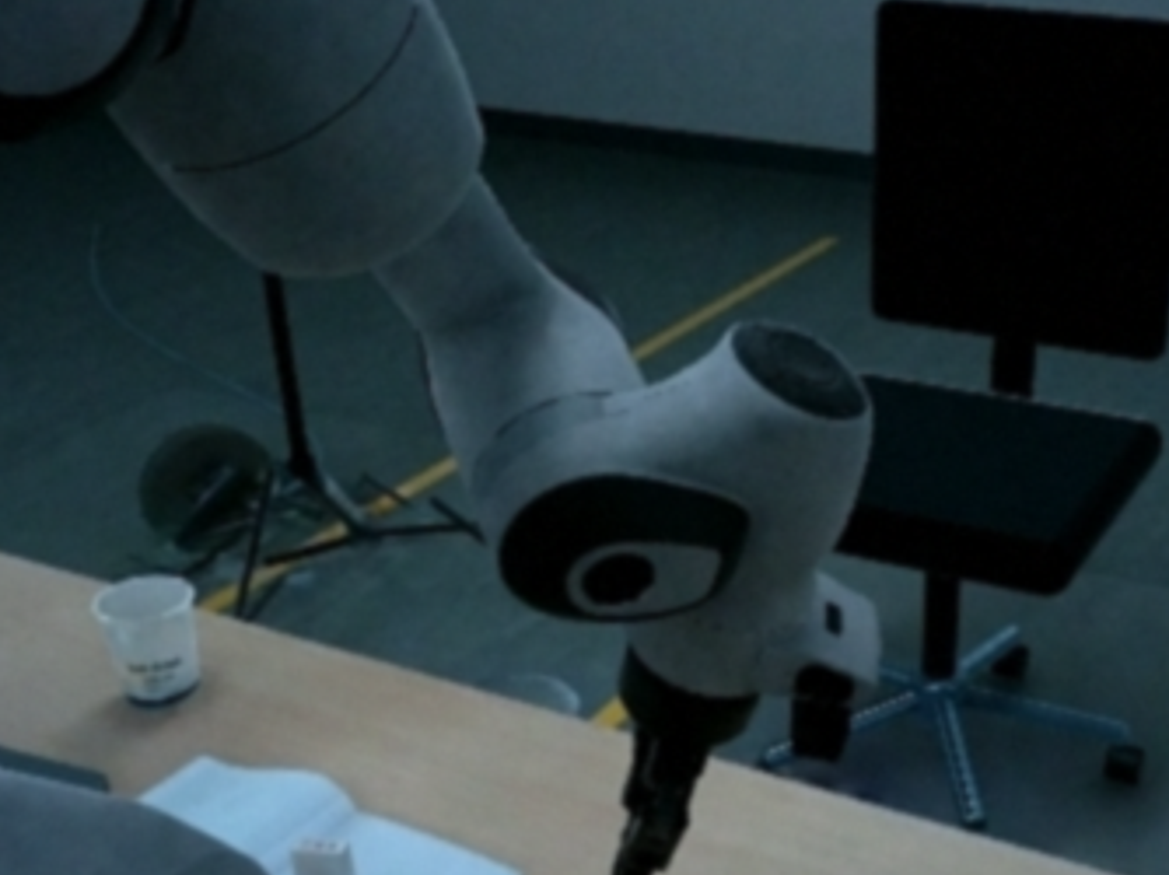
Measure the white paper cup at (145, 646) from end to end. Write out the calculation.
True span ≈ 10.6 cm
Edge pixels: (140, 577), (151, 710)
Span in pixels = √((151 − 140)² + (710 − 577)²) = 133 px
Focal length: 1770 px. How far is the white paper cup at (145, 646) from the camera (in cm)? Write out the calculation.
Distance from the camera = focal length × true span / span in pixels = 1770 × 10.6 / 133 = 141.1 cm
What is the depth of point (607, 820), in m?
1.248
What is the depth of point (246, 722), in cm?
135.8
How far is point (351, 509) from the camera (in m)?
2.751
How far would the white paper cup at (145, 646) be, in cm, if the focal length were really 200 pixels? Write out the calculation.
Distance from the camera = focal length × true span / span in pixels = 200 × 10.6 / 133 = 15.9 cm
